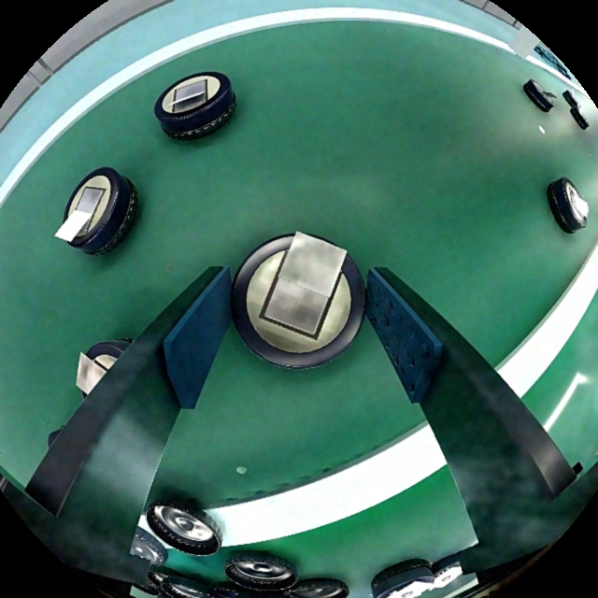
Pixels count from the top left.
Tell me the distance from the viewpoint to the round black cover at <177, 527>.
about 10.3 cm
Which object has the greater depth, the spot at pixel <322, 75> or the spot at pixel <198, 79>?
the spot at pixel <322, 75>
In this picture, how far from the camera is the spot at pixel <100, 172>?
about 10.0 cm
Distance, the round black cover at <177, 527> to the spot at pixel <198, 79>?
about 30.9 cm
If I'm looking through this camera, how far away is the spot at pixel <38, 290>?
about 11.9 cm
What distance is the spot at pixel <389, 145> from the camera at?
about 13.1 cm
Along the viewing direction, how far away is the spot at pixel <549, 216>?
about 13.2 cm
